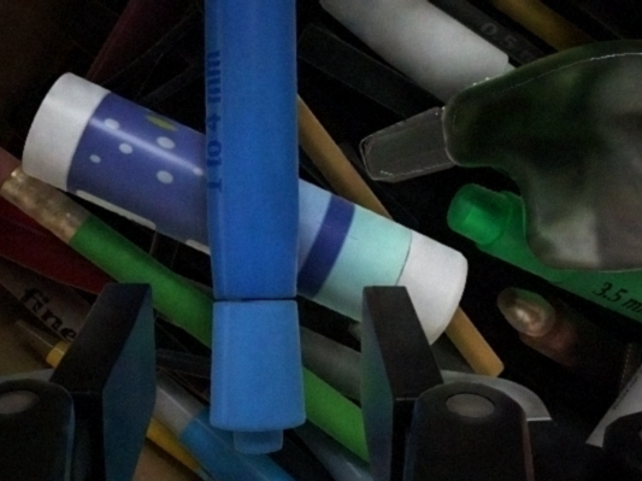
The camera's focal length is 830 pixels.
**Please estimate the fingertips' distance from the green pencil at (52, 203). Answer in m. Leave out the unit.**
0.067

**closer to the fingers: the blue glue stick at (160, 197) or the point at (366, 128)**
blue glue stick at (160, 197)

**How far past the fingertips, in the pointing direction, is the point at (517, 139)? Answer in m. Leave out the unit.**
0.050

**What left-right and up-down translation of the end effector aligns it with the point at (517, 139), leaving depth alone? Answer in m. Leave out the unit. Use signs: + is left and down.**
-0.054, -0.024

**Estimate how far the point at (23, 234) sits to the left or right of the gripper tips. Answer in m. Leave out the unit. Use signs: + is left.**
0.058

